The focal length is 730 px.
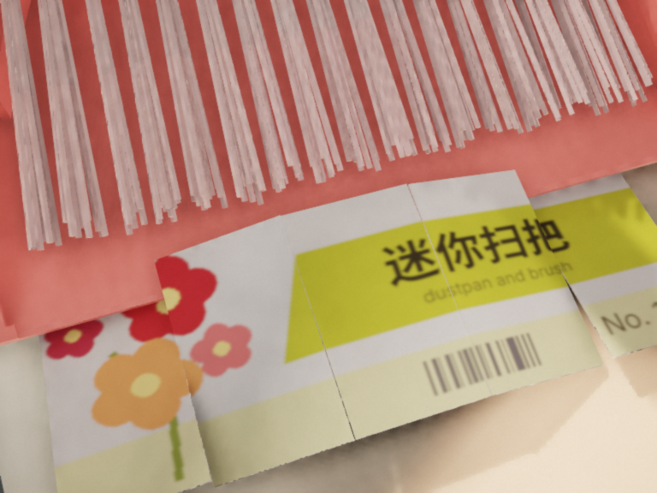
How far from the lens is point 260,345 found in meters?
0.12

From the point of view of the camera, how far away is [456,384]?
4.75 inches

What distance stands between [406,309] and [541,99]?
5.1 cm

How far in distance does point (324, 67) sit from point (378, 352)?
53 millimetres

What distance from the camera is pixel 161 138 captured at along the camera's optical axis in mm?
127

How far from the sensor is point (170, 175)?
0.13m

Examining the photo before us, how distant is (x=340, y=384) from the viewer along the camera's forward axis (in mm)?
119

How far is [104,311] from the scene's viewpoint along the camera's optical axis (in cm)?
12.8

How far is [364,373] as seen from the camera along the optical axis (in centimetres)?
12.0

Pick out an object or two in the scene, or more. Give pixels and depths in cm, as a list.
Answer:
- paper label card (470, 336): 12.4 cm
- coral red brush (64, 142): 12.5 cm

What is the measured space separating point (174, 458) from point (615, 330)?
0.08 metres

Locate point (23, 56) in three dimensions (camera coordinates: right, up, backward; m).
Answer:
(-0.052, 0.032, -0.125)

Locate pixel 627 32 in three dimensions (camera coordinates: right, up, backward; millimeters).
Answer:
(59, 42, -144)

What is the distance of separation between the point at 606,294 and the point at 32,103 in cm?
10.7

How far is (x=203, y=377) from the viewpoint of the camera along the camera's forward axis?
123mm
